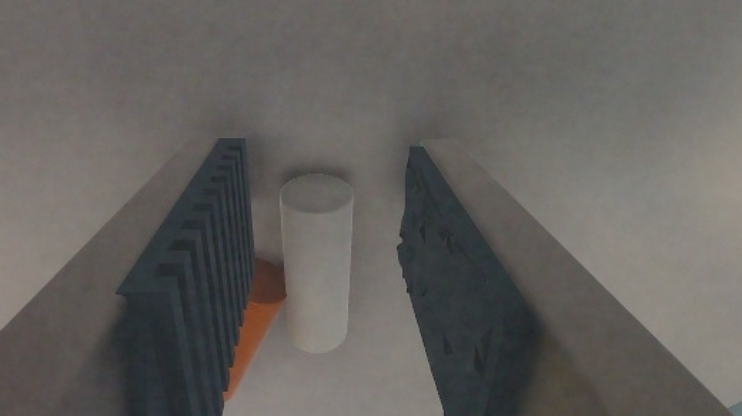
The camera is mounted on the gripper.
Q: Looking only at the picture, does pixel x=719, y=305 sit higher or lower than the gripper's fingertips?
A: Pixel x=719, y=305 is lower in the picture.
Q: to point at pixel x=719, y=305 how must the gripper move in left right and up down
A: About 0.11 metres right and 0.04 metres down.
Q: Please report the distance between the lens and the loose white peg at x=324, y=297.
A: Approximately 0.09 metres.
